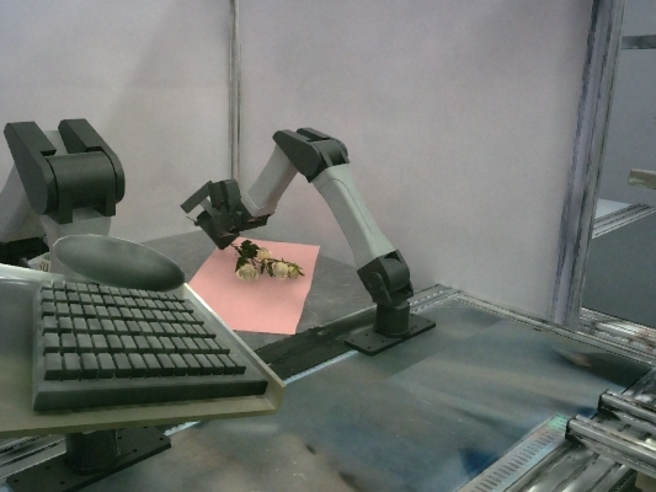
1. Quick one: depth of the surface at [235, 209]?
145.9 centimeters
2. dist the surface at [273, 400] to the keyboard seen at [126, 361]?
8.7 centimeters
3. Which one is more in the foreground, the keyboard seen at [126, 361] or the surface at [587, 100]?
The keyboard seen at [126, 361]
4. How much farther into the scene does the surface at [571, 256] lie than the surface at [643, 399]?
26.4 centimeters
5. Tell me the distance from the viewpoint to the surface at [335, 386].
109.1 centimeters
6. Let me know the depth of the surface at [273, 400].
35.5 centimeters
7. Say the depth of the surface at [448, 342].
127.0 centimeters
